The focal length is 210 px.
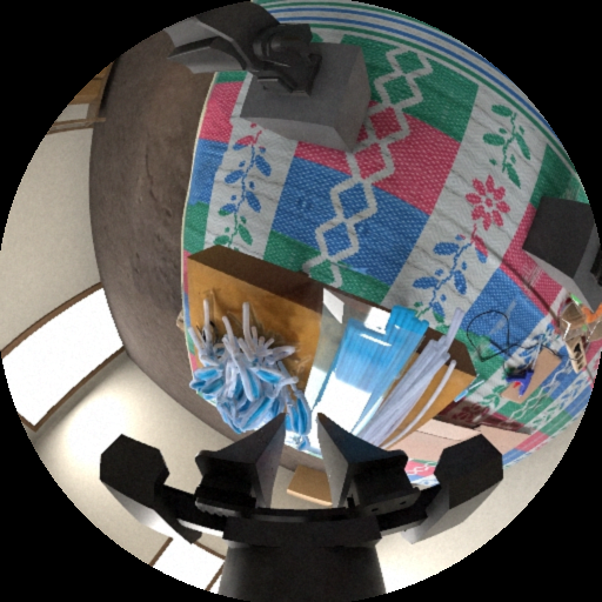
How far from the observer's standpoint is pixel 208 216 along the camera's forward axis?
505 mm

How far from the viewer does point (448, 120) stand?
0.724ft

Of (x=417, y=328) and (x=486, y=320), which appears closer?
(x=417, y=328)

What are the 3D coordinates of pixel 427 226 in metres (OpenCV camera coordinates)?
(0.249, -0.147, 0.344)

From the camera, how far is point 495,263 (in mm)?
307

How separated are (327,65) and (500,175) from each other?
377mm

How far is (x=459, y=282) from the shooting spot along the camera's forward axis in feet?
1.199

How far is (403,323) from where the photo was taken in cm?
17.0

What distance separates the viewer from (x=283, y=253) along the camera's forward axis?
479mm

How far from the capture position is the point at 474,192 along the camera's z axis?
271 mm

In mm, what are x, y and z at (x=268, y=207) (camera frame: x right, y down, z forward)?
(-73, -210, 437)

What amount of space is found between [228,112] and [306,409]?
0.642 metres

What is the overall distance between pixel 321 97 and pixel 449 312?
1.576 ft

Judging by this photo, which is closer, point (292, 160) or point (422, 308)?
point (292, 160)

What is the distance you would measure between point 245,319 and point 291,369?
10.3cm

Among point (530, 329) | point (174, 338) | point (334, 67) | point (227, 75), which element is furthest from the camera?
point (174, 338)

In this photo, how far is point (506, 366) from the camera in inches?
15.08
